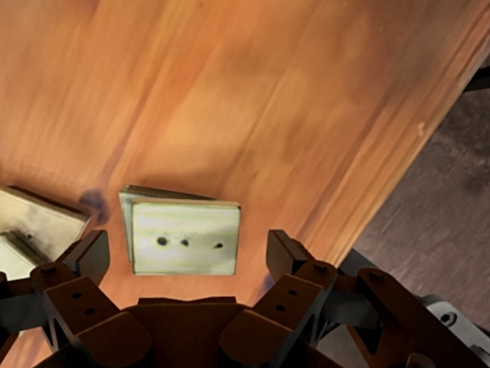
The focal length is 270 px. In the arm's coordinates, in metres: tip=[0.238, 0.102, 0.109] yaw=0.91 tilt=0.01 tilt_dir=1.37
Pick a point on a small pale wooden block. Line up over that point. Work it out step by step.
Small pale wooden block: pixel (153, 226)
Spot straight below the gripper: (189, 233)
Offset right in the image: about -0.020 m
Offset up in the image: about 0.005 m
Image right, in the arm's axes = (cos(yaw), sin(yaw)) = (cos(0.91), sin(0.91)) = (0.614, 0.790)
Image up, in the arm's axes = (-sin(yaw), cos(yaw)) = (-0.790, 0.614)
Move = offset right * image right + offset up * image up = -0.020 * (0.614, 0.790) + 0.005 * (-0.790, 0.614) = (-0.016, -0.013) m
Goal = tip + move = (0.238, 0.102) + (-0.016, -0.013) = (0.222, 0.089) m
Distance to move = sqrt((-0.016)^2 + (-0.013)^2) = 0.021 m
Lined up before the move (within 0.02 m)? 0.021 >= 0.02, so no
